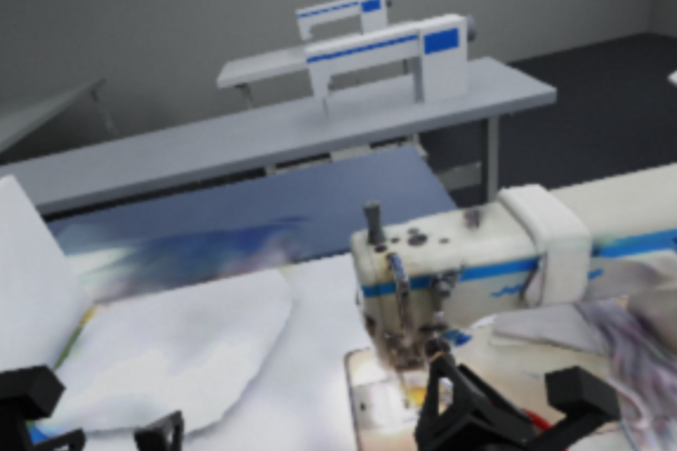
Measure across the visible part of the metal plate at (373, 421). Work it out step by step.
Physical span ~ 6.0 cm
Opposite edges: (370, 387), (379, 434)
Span in pixels = sqrt((379 - 370)**2 + (434 - 387)**2) = 48 px
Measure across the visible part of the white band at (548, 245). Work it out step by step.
Physical span ~ 11.6 cm
Opposite edges: (534, 184), (562, 304)
Span in pixels = sqrt((562 - 534)**2 + (304 - 184)**2) = 123 px
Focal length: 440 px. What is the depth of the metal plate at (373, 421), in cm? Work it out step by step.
Depth = focal length * physical span / span in pixels = 440 * 6.0 / 48 = 55.0 cm
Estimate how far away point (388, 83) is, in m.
1.68
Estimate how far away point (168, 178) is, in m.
1.33
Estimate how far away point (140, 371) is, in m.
0.64
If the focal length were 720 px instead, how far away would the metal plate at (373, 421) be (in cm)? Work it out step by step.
Depth = focal length * physical span / span in pixels = 720 * 6.0 / 48 = 90.0 cm
